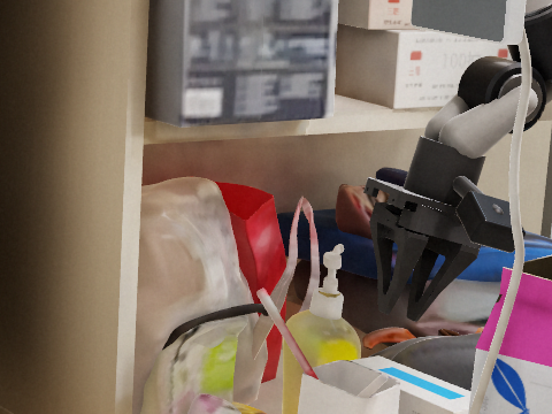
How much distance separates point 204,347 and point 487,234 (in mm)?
390

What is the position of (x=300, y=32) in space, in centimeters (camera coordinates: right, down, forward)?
(2.1, -15.1, 162.6)

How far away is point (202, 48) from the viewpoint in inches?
61.38

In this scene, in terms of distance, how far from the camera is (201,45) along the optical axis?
1.558m

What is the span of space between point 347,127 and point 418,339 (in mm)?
211

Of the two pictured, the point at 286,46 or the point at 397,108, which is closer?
the point at 286,46

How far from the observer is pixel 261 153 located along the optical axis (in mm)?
2019

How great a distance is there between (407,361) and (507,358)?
1.466 ft

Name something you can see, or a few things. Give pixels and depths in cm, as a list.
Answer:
- translucent pouch (176,392): 171.8 cm
- off-white power cord (520,115): 122.0 cm

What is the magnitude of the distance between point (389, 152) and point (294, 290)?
0.212 metres

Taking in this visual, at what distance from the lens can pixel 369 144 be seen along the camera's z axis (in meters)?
2.114

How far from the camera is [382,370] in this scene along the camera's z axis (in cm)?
165.4

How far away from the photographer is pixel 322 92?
1655 mm

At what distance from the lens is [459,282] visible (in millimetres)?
1861

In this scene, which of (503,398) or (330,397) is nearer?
(503,398)

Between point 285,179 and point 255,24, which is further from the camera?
point 285,179

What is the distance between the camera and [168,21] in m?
1.556

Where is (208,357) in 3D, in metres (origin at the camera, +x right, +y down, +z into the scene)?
(-0.062, 0.139, 1.733)
